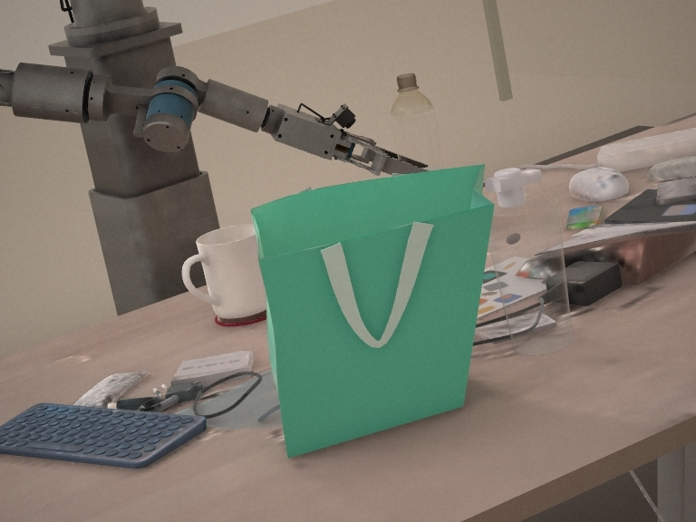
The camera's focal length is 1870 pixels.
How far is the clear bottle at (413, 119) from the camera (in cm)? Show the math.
Physical span ≈ 12.8 cm
Edge pixels: (406, 74), (421, 168)
Span in pixels = √((421 − 406)² + (168 − 74)²) = 95 px
Distance = focal length × physical span / span in pixels = 1870 × 12.8 / 95 = 252.0 cm
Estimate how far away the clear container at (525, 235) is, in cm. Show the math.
Physical span ≈ 20.8 cm
Edge pixels: (520, 170), (535, 356)
Span in pixels = √((535 − 520)² + (356 − 170)²) = 187 px
Distance = focal length × physical span / span in pixels = 1870 × 20.8 / 187 = 208.0 cm
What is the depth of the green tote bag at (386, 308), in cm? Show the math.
Physical span ≈ 25.9 cm
Edge pixels: (365, 180), (405, 423)
Span in pixels = √((405 − 365)² + (423 − 180)²) = 246 px
Distance = focal length × physical span / span in pixels = 1870 × 25.9 / 246 = 196.9 cm
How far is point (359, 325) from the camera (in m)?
1.86
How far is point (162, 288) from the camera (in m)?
2.69
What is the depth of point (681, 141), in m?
2.79
